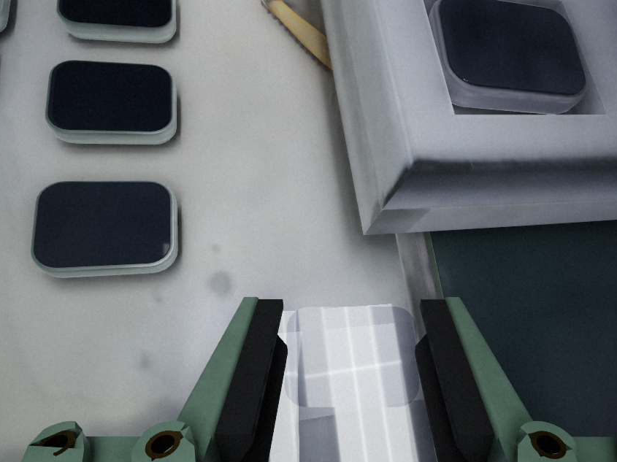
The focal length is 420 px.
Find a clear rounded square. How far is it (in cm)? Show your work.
Pixel: (331, 371)
Edges: (351, 306), (351, 407)
Span in pixels = 407 - 306 = 101 px
Actual span ≈ 3.3 cm
Distance from the camera = focal length · actual span / span in pixels = 420 · 3.3 / 101 = 13.7 cm
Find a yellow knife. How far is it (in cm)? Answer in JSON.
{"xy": [291, 20], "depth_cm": 21.1}
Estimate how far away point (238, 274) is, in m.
0.169
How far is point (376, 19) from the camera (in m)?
0.120
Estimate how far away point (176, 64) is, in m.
0.196
